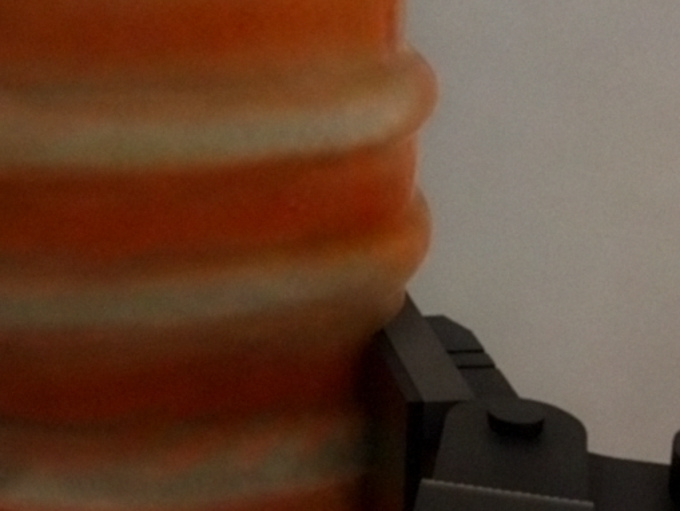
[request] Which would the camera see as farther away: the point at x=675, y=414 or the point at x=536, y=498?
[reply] point at x=675, y=414
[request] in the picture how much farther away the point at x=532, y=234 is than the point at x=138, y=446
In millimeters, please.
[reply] 85
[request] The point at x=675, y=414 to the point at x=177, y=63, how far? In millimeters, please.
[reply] 136
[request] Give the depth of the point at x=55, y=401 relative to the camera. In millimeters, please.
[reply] 129
